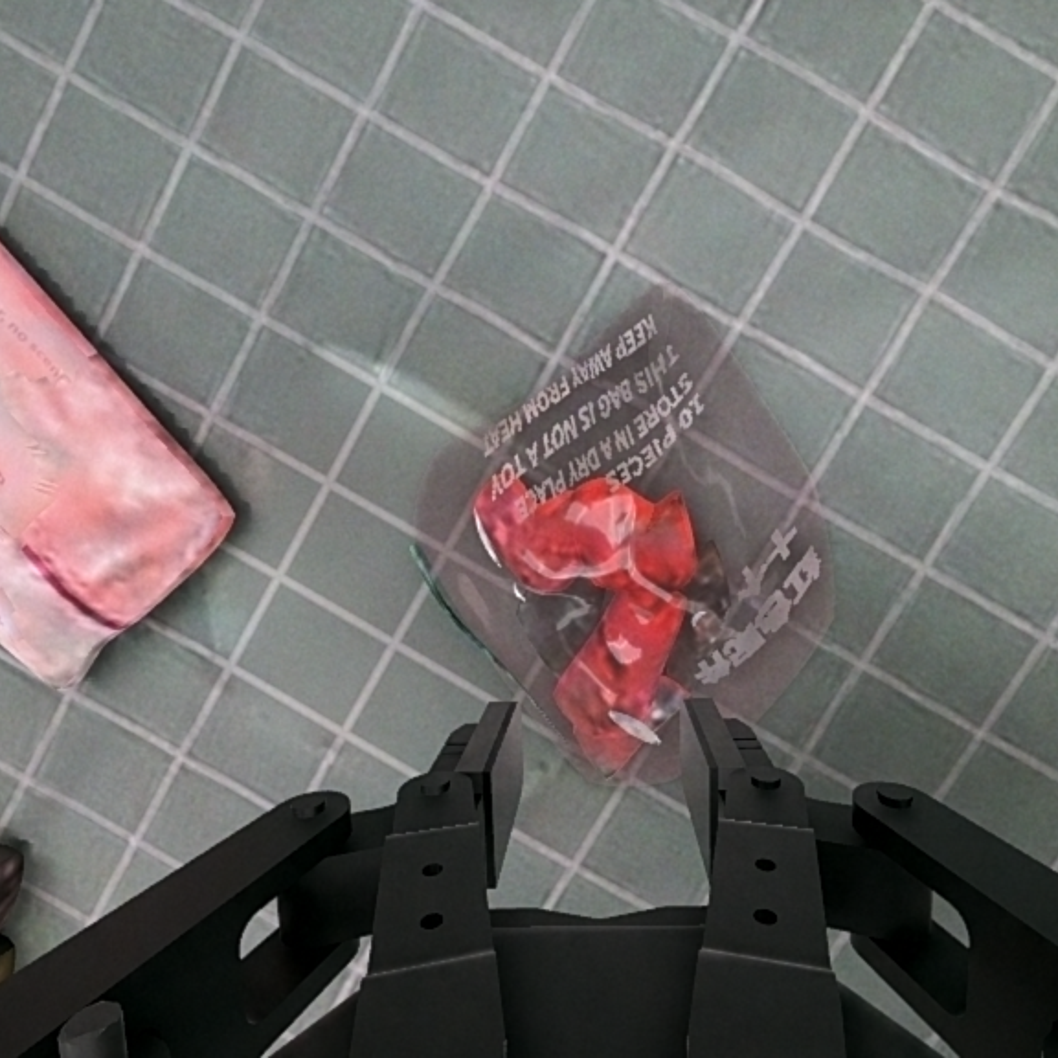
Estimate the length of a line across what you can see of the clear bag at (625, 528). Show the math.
Actual size ≈ 13.4 cm
Endpoints: (525, 398), (765, 712)
Apparent size = √((765 − 525)² + (712 − 398)²) = 395 px
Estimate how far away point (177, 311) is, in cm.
22.7
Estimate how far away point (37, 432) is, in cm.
20.9
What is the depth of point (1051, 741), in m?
0.23
